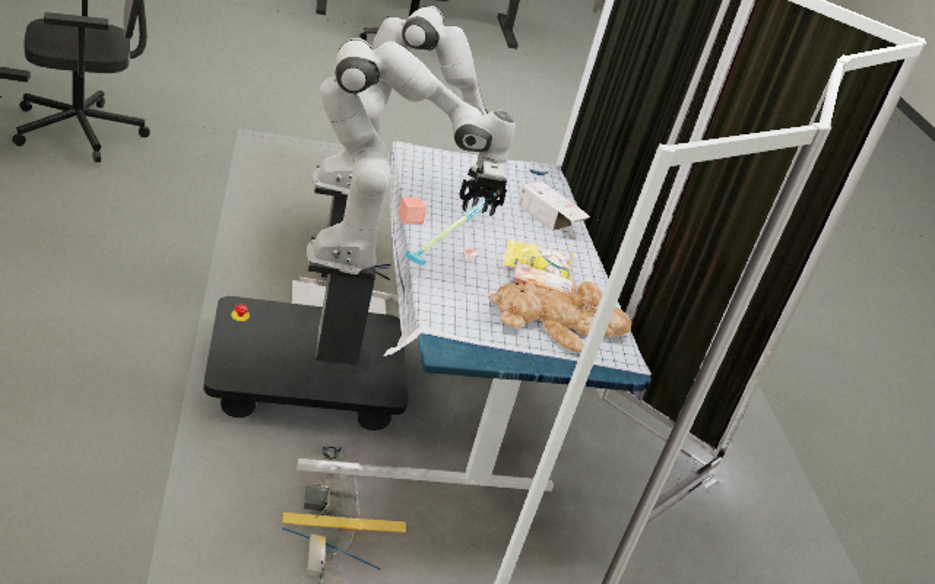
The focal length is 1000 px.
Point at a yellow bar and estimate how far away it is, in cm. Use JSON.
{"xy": [322, 523], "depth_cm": 320.9}
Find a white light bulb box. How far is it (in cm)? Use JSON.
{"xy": [538, 202], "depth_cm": 371.1}
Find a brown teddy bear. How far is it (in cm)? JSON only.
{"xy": [569, 307], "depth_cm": 313.9}
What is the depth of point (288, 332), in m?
3.77
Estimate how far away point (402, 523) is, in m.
3.28
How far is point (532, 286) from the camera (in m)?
3.14
